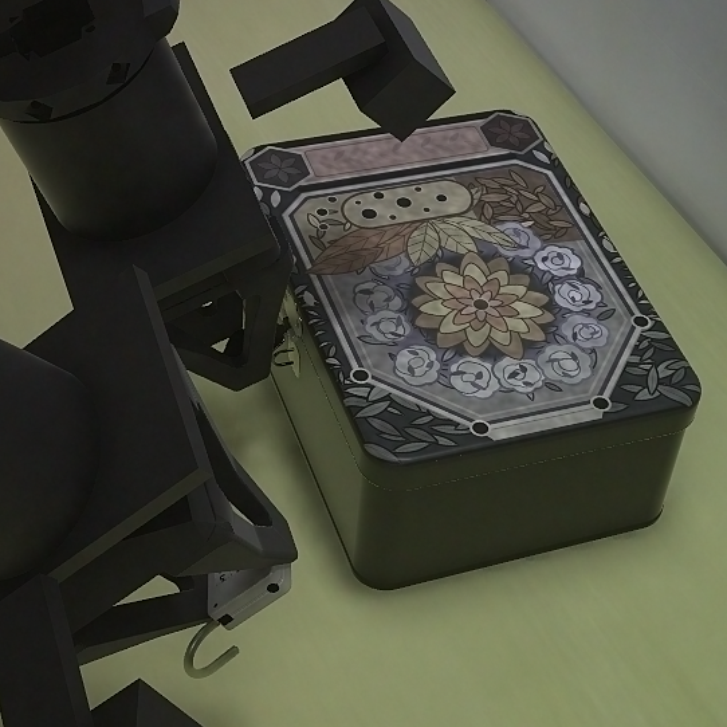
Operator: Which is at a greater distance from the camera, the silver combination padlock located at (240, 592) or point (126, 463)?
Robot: The silver combination padlock located at (240, 592), it's more distant.
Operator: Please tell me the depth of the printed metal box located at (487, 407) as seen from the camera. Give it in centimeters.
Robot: Somewhere near 59.1 cm.
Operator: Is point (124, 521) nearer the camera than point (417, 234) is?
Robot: yes
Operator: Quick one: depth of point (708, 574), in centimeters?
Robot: It's roughly 63.7 cm from the lens.
